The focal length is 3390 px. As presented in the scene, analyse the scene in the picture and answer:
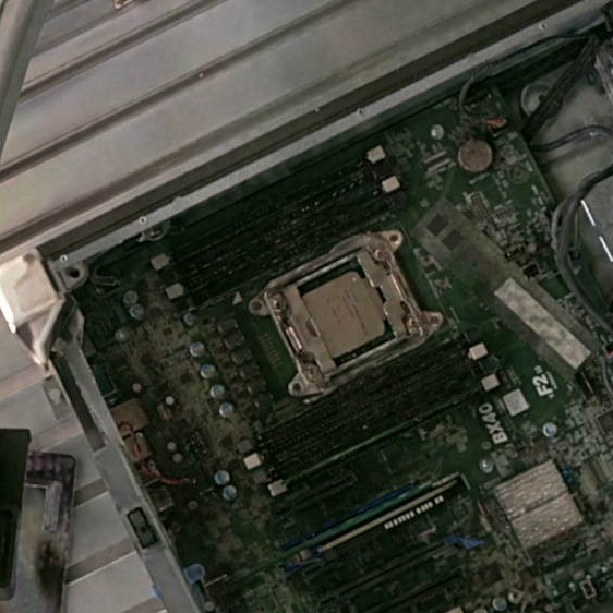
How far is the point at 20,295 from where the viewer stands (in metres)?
1.92

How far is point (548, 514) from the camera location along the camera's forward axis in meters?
2.04

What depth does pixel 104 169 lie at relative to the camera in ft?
6.89

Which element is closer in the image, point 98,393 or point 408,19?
point 98,393

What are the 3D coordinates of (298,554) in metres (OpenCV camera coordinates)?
(-0.005, 0.150, 2.044)

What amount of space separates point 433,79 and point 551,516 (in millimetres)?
290

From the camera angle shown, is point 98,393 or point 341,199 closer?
point 98,393

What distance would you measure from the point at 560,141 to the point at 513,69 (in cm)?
5.3

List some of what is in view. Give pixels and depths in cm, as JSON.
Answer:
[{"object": "ram stick", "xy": [456, 398], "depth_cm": 202.3}, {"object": "expansion card", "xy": [334, 544], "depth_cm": 198.5}, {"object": "cpu", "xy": [345, 314], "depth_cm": 205.6}, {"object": "green memory module", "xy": [541, 317], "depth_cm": 205.6}]

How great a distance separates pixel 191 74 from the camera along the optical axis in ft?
6.92

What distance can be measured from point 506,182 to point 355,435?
180 millimetres

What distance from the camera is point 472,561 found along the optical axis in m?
2.05

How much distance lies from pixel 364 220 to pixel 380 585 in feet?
0.73

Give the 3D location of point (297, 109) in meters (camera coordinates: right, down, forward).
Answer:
(-0.006, -0.122, 2.098)

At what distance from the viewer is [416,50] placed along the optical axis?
209.8cm

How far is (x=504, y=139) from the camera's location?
2067 millimetres

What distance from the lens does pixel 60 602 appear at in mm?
2076
